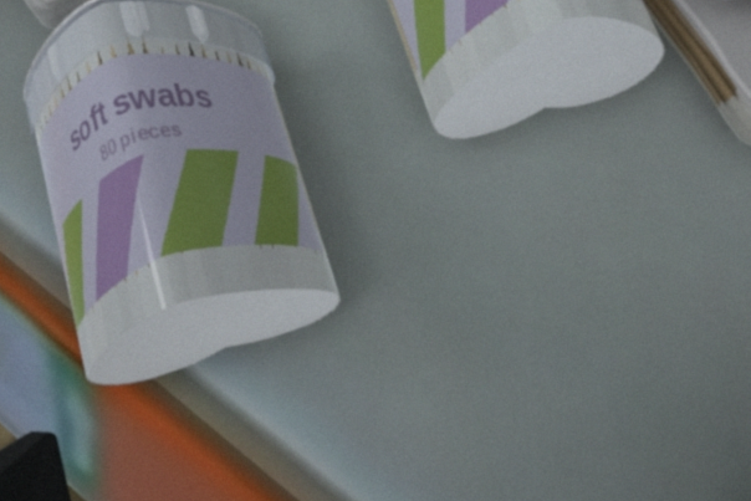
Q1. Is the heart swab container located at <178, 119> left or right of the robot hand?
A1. left

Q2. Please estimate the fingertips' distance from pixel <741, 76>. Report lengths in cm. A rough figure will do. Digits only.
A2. 16

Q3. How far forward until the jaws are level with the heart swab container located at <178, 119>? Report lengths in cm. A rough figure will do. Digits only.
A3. 11

